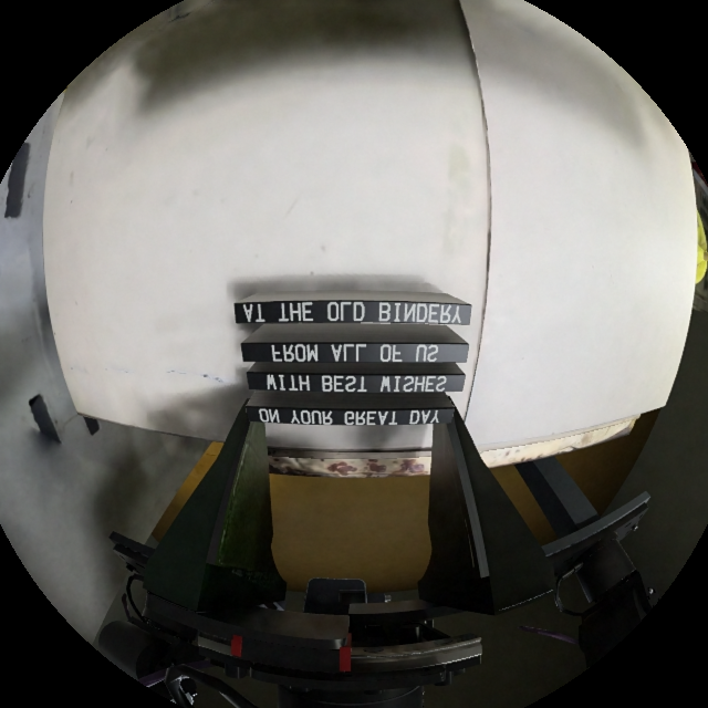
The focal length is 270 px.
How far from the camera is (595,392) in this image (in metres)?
0.110

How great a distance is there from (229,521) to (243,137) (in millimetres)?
133

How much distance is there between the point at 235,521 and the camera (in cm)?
6.9

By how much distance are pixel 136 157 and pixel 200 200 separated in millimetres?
50

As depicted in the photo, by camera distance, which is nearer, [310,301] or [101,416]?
[310,301]

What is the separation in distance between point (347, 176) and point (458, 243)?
0.047m

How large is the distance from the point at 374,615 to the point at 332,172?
171 mm

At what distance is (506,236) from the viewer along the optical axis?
3.36 inches

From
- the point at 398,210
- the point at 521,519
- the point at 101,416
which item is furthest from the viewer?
the point at 101,416

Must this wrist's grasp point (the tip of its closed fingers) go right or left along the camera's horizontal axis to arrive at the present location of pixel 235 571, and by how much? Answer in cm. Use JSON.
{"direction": "left", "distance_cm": 4.0}

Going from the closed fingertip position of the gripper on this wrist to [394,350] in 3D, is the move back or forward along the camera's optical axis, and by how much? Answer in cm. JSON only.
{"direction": "back", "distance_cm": 2.9}

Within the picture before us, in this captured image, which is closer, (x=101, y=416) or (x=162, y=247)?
(x=162, y=247)

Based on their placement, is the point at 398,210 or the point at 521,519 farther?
the point at 398,210

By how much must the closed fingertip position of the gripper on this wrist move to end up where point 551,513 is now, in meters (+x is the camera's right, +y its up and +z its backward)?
(0.257, -0.181, -0.133)

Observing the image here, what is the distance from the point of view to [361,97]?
2.69 inches

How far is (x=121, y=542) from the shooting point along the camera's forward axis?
17.0 centimetres

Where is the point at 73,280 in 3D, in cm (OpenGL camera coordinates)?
(-15.7, 4.1, -8.8)

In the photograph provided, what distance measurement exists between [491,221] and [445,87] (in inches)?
2.38

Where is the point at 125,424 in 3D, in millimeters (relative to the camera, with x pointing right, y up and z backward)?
(-139, -43, -120)

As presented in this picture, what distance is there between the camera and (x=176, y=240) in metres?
0.086

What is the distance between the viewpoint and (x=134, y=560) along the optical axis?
161 mm

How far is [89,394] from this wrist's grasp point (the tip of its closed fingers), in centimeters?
17.0

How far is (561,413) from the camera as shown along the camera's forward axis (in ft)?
0.375

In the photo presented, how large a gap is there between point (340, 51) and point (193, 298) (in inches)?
4.75

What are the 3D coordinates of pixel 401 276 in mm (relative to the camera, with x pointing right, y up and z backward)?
(17, 28, -94)

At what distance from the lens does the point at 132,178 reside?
7.4 cm

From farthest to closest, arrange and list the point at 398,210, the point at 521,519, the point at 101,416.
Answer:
the point at 101,416
the point at 398,210
the point at 521,519
